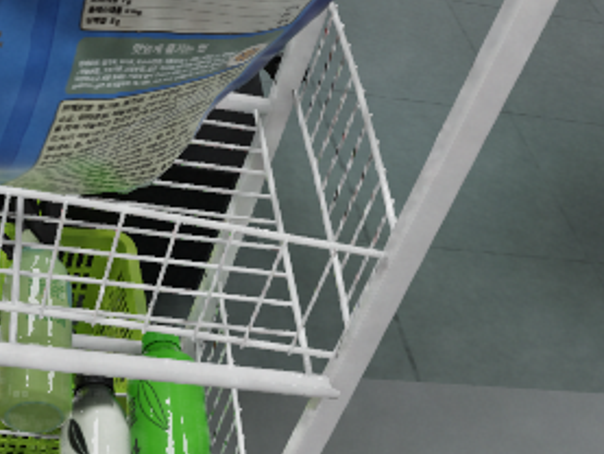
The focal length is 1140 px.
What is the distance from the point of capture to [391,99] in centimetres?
211.1

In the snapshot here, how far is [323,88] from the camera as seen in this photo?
207.0 centimetres

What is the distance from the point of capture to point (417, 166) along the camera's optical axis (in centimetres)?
197.3

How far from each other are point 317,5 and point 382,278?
0.137 meters

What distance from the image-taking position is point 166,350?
0.889 m

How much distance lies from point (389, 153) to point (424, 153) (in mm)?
70

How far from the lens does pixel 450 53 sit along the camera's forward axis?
7.568ft

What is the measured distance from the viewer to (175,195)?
55.07 inches

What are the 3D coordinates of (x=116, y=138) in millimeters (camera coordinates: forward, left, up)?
(567, 93, 45)

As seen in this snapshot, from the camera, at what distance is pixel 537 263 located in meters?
1.873

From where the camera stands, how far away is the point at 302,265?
5.540ft

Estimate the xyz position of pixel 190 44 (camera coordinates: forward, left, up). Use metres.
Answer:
(0.533, 0.052, 0.086)

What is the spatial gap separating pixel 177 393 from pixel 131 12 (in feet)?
1.367
